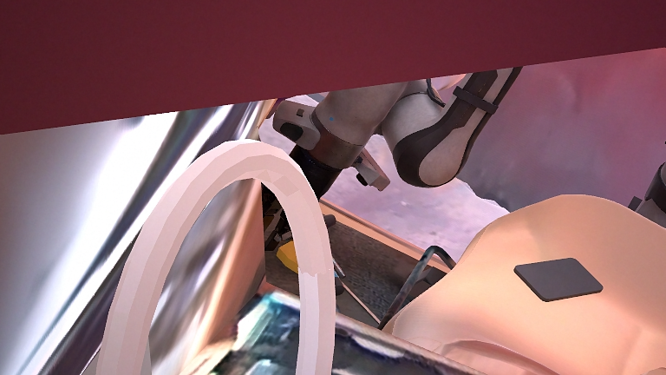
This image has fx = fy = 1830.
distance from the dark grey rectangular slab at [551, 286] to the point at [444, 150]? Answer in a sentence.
The distance of the dark grey rectangular slab at [551, 286] from the point at [444, 150] is about 0.25 m.
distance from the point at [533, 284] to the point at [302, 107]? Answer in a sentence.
The distance of the point at [533, 284] from the point at [302, 107] is about 0.44 m.
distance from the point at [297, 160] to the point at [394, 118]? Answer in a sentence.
The distance of the point at [297, 160] from the point at [394, 118] is about 0.15 m.
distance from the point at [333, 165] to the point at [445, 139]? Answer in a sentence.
The distance of the point at [333, 165] from the point at [445, 139] is about 0.17 m.
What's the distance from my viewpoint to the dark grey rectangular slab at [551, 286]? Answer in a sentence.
The camera is separated from the dark grey rectangular slab at [551, 286] by 2.39 m.
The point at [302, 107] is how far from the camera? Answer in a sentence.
The distance between the lens and the point at [302, 107] is 2.59 m.
